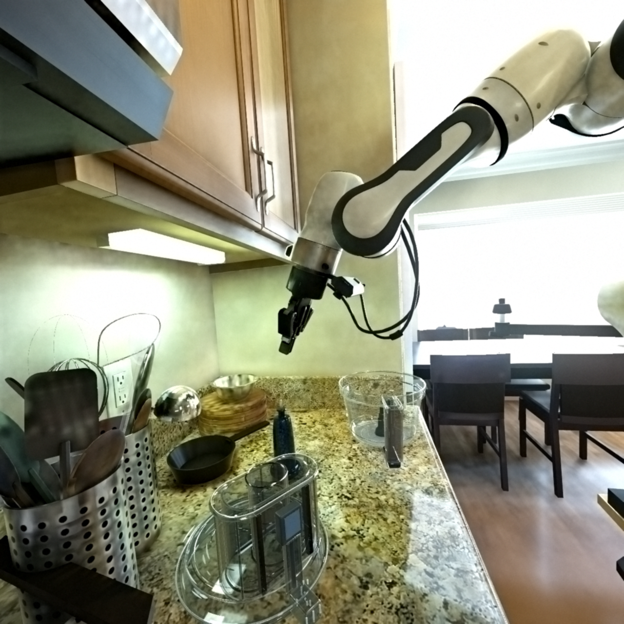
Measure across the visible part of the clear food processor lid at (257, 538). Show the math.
Actual size: about 20.1 cm
Opposite edges: (188, 538), (328, 538)
Size in the image = 328 - 188 = 140 px
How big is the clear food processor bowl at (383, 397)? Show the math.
Actual size: about 17.0 cm
Opposite edges: (345, 408), (417, 425)
Size in the image = sqrt((417 - 345)^2 + (425 - 408)^2) = 74 px
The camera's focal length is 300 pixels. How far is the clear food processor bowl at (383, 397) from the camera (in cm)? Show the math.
Depth = focal length * actual size / size in the image = 300 * 17.0 / 74 = 68.9 cm
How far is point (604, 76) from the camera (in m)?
0.387
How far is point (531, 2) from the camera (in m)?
1.298
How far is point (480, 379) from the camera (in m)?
1.760
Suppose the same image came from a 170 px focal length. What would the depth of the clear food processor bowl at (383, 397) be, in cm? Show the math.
Depth = focal length * actual size / size in the image = 170 * 17.0 / 74 = 39.1 cm
